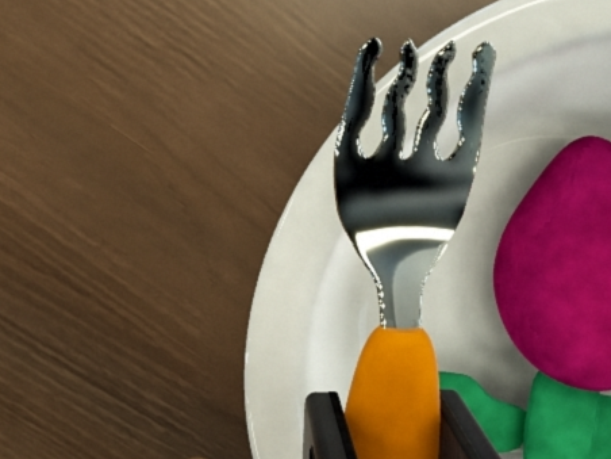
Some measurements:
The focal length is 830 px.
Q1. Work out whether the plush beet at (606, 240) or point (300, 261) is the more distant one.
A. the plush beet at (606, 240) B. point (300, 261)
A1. A

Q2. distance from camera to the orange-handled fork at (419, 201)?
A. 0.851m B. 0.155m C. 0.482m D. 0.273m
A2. B

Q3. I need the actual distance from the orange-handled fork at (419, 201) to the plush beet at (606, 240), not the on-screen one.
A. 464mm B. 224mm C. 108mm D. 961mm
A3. C

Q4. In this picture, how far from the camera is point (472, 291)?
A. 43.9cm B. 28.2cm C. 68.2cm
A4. B

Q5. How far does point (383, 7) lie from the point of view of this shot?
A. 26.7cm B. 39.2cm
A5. A

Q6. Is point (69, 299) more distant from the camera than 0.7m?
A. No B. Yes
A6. A

